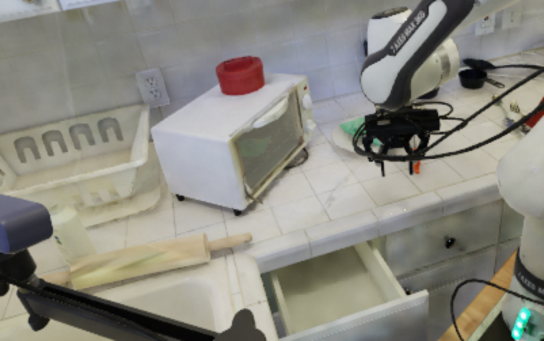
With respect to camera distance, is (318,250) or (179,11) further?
(179,11)

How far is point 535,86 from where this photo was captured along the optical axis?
1.347 m

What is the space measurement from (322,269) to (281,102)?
0.421 meters

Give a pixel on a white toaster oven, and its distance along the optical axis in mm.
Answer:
(242, 151), 988 mm

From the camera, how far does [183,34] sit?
1292mm

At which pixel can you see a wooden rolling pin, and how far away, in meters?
(190, 246), 0.910 meters

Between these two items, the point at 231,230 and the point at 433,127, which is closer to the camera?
the point at 433,127

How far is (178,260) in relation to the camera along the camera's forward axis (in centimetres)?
91.0

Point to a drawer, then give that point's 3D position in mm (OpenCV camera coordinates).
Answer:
[474,232], at (495, 152, 1071)

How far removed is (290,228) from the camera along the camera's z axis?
0.982m

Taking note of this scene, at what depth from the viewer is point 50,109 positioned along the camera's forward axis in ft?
4.332

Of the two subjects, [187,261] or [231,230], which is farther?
[231,230]

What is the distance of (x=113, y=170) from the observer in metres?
1.060

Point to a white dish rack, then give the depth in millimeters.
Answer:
(59,182), 1047 millimeters

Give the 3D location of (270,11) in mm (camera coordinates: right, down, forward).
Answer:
(-2, -469, 1310)

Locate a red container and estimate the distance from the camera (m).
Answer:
(246,79), 1.107 m

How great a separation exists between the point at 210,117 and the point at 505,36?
44.82 inches

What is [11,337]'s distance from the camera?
885 mm

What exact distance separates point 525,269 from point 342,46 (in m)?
0.927

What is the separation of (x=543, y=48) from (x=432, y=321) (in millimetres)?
1097

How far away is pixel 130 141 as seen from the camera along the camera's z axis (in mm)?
1375

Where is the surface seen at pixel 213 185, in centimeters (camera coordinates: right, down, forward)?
(-13.0, 3.3, 103.0)
